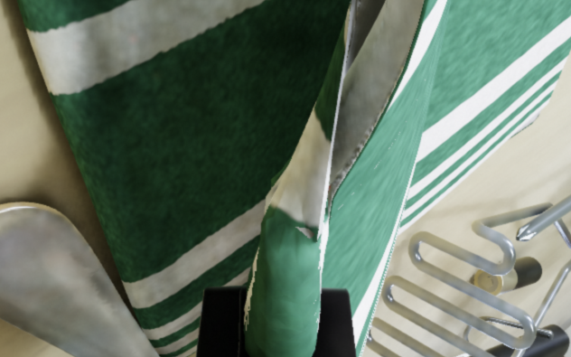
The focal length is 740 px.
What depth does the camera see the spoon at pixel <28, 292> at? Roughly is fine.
14 centimeters
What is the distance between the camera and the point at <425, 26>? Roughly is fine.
11 centimeters
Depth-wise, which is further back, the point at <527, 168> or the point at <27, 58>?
the point at <527, 168>
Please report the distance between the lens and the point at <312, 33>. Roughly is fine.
14 centimeters
